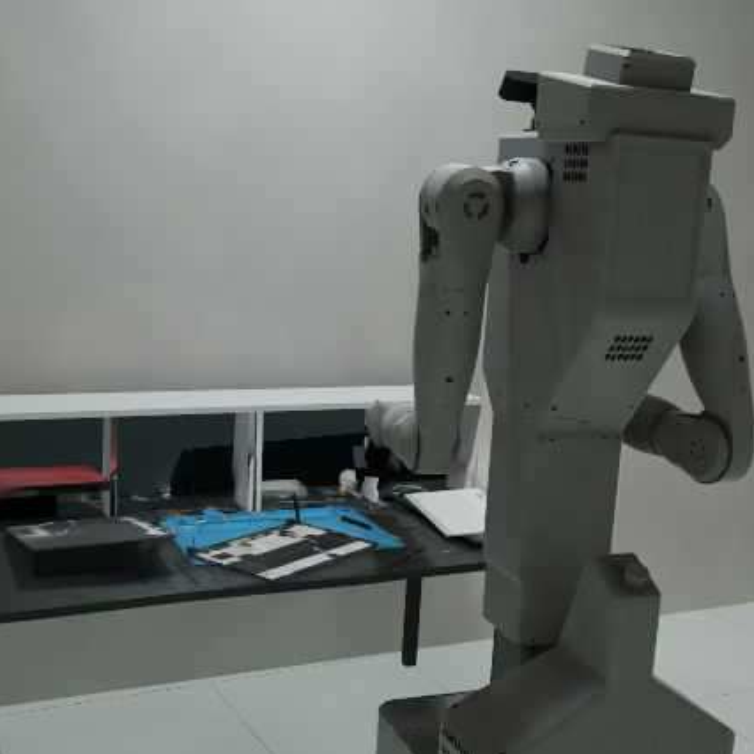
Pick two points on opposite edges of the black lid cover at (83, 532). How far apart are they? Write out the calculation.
Real size ≈ 26.0 cm
Endpoints: (17, 540), (157, 525)
Size in the image = √((157 - 17)² + (540 - 525)²) = 141 px
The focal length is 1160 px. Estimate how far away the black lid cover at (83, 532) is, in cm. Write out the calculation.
Depth = focal length · real size / size in the image = 1160 · 26.0 / 141 = 213.9 cm
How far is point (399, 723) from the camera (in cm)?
218.3
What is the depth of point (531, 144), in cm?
194.5
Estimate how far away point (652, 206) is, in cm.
176.7
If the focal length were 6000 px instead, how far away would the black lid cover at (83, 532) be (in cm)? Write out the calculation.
Depth = focal length · real size / size in the image = 6000 · 26.0 / 141 = 1106.4 cm
